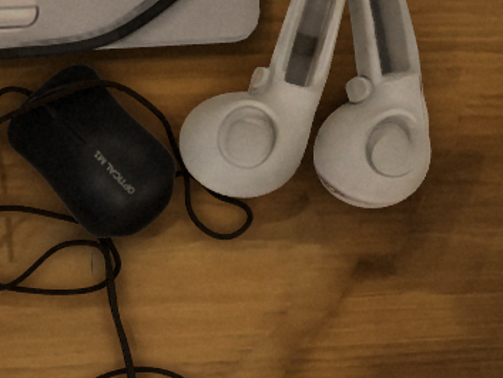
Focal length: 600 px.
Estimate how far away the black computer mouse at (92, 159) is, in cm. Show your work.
True size ≈ 6.1 cm
Edge pixels: (55, 193), (137, 121)
Size in the image = √((137 − 55)² + (193 − 121)²) = 109 px
Depth = focal length × true size / size in the image = 600 × 6.1 / 109 = 33.6 cm
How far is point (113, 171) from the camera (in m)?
0.327
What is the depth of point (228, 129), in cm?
32.2
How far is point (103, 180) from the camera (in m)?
0.327
